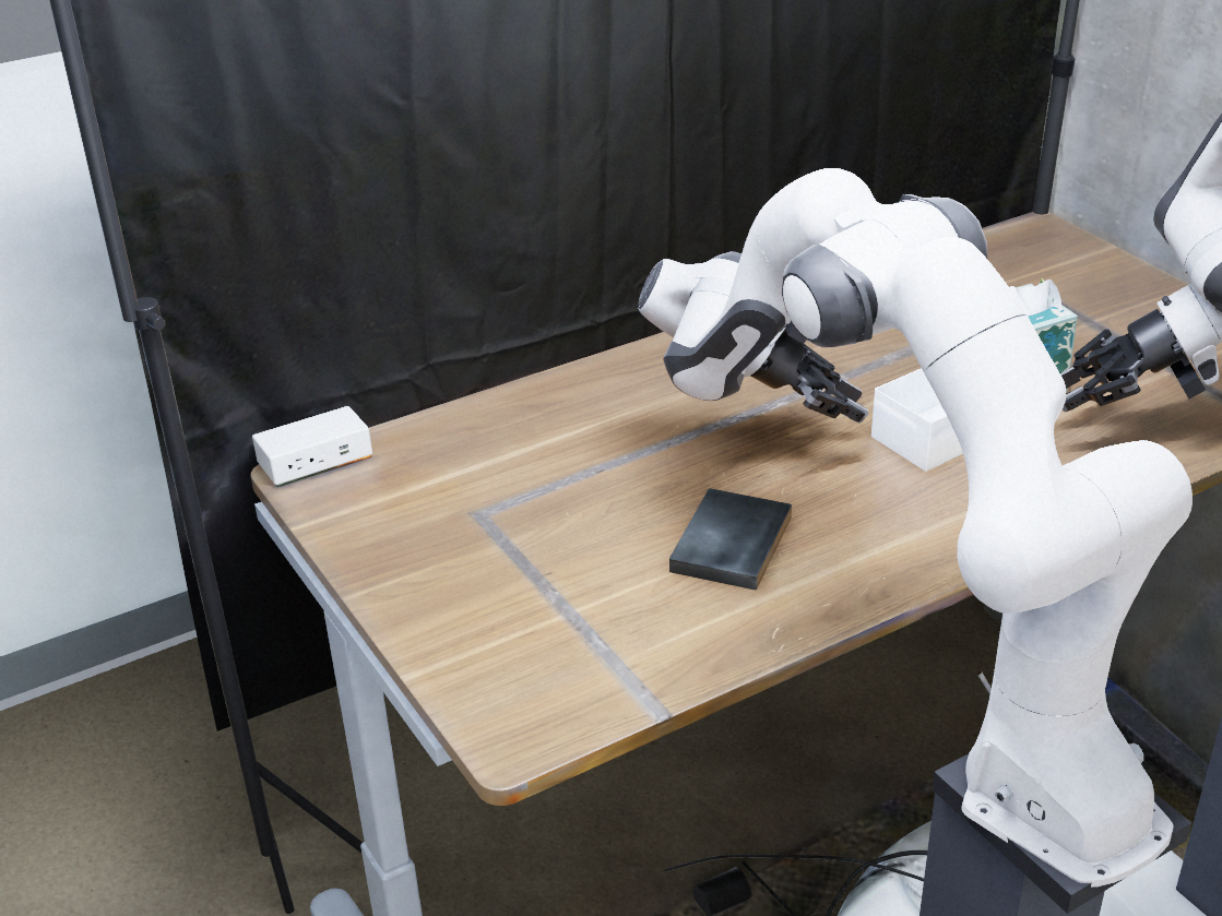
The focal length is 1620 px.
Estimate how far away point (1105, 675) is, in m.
1.58
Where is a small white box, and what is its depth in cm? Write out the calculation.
Location: (283, 466)
Edge pixels: (258, 463), (369, 429)
Apparent size = sqrt((369 - 258)^2 + (463 - 429)^2) = 116 px
True size ≈ 15.4 cm
Distance = focal length * true size / apparent size = 1620 * 15.4 / 116 = 215.1 cm
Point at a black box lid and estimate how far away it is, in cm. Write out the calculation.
Location: (736, 540)
Edge pixels: (685, 528), (777, 548)
Apparent size = sqrt((777 - 685)^2 + (548 - 528)^2) = 94 px
True size ≈ 11.9 cm
Distance = focal length * true size / apparent size = 1620 * 11.9 / 94 = 205.1 cm
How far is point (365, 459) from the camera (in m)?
2.22
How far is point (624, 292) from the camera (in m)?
2.43
